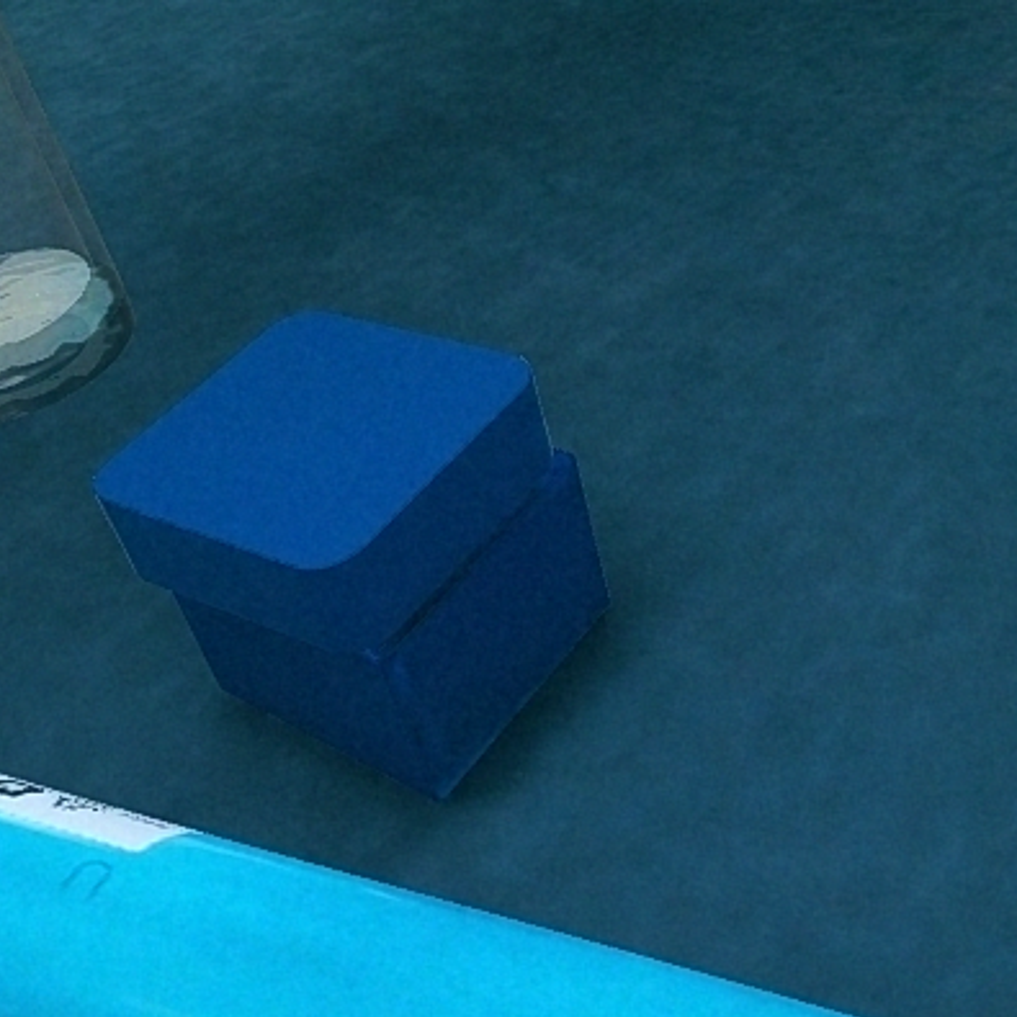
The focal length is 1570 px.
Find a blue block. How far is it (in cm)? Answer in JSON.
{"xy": [351, 449], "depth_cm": 26.7}
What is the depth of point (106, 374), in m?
0.418
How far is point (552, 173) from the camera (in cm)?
45.0
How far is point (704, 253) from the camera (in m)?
0.402
